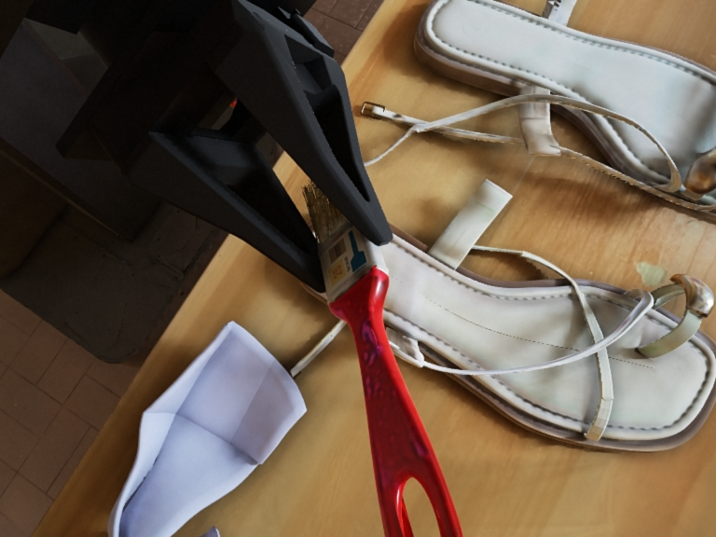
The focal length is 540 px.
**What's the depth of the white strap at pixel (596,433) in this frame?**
Approximately 304 millimeters.

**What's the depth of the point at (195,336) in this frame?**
Approximately 338 millimeters.

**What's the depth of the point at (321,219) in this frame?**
Approximately 211 millimeters.

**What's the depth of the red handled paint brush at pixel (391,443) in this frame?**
Approximately 131 millimeters.

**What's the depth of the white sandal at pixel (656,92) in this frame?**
Approximately 366 millimeters.

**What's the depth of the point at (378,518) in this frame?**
Approximately 311 millimeters.

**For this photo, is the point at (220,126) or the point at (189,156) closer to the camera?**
The point at (189,156).

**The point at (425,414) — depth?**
Approximately 326 millimeters.

